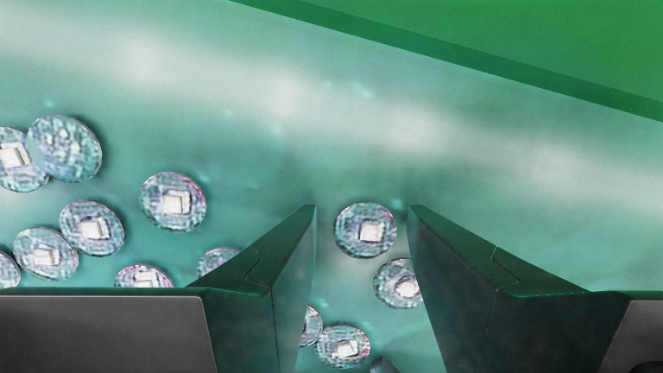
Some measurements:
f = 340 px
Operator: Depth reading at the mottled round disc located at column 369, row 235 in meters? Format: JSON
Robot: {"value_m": 0.111}
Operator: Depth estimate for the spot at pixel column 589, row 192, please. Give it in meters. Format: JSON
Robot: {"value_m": 0.109}
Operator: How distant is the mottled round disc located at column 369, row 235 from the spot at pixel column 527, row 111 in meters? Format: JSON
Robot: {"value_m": 0.061}
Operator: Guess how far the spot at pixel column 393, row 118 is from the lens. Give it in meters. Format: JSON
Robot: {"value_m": 0.102}
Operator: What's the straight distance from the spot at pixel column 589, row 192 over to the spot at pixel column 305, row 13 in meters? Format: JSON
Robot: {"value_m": 0.105}
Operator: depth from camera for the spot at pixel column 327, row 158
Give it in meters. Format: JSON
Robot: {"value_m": 0.106}
